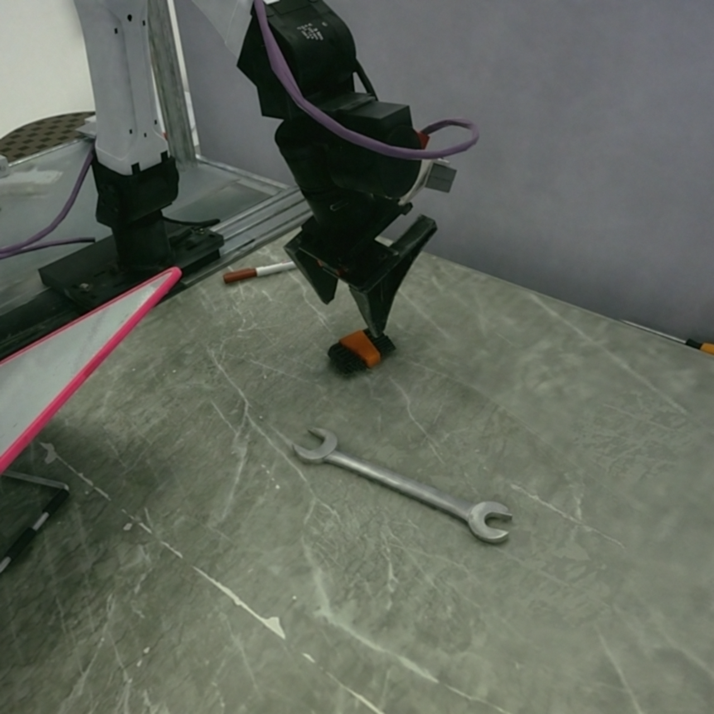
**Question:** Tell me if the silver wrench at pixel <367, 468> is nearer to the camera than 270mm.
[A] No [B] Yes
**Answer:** [A]

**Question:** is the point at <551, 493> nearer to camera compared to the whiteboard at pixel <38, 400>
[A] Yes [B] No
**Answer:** [B]

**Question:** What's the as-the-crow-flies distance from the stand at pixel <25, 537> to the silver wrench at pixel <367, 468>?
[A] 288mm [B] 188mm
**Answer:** [A]

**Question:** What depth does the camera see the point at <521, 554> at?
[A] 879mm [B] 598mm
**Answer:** [B]

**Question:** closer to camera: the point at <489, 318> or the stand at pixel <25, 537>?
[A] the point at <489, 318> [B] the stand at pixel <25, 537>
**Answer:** [B]

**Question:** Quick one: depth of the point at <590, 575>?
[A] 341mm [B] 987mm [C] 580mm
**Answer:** [C]

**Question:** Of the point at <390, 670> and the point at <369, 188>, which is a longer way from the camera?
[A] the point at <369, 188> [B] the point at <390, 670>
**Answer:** [A]

